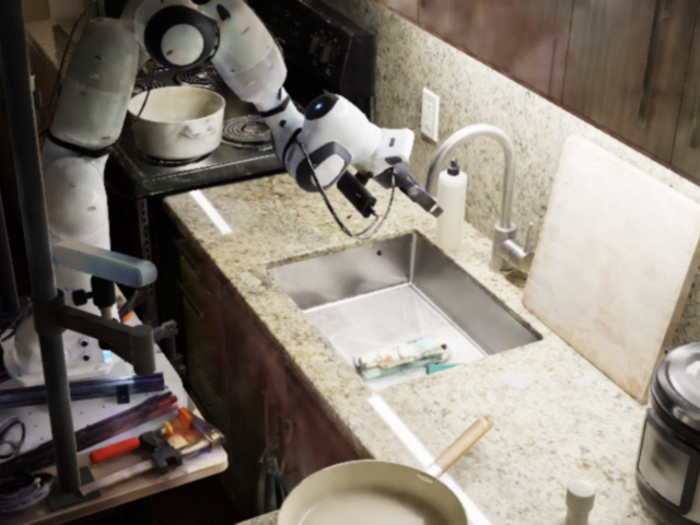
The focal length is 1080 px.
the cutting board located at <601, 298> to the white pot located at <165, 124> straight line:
3.8 ft
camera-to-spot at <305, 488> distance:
5.5 ft
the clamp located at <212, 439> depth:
6.1 ft
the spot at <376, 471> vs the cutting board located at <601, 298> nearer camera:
The spot at <376, 471>
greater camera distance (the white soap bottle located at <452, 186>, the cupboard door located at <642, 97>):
The white soap bottle
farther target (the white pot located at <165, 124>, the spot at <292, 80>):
The spot at <292, 80>
